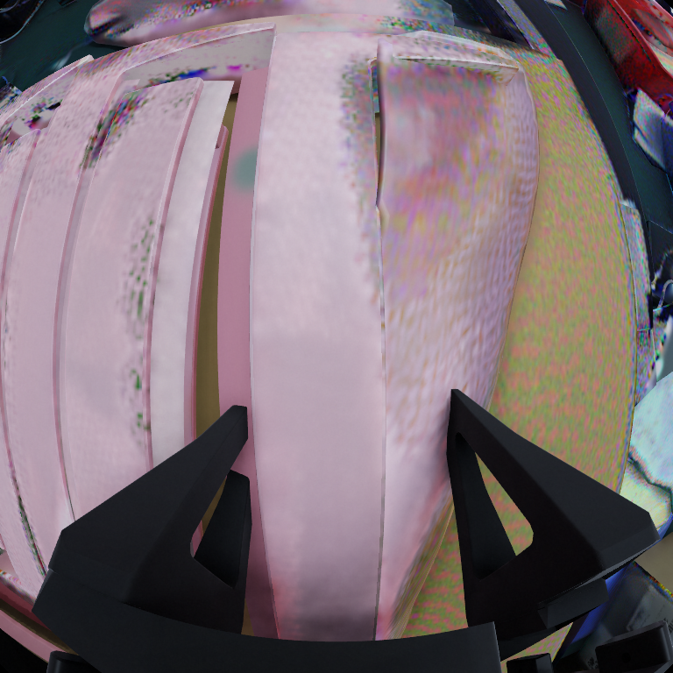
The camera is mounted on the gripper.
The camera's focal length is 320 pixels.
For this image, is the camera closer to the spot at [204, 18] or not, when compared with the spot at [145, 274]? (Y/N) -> N
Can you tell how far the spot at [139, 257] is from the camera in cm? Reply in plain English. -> Looks like 8.5cm.
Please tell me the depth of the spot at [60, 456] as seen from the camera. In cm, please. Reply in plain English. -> About 8.7cm from the camera.
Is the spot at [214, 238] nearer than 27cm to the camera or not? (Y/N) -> Y
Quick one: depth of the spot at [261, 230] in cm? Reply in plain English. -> 8.9cm, roughly.
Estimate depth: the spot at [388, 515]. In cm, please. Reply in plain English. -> It's about 9.0cm away.
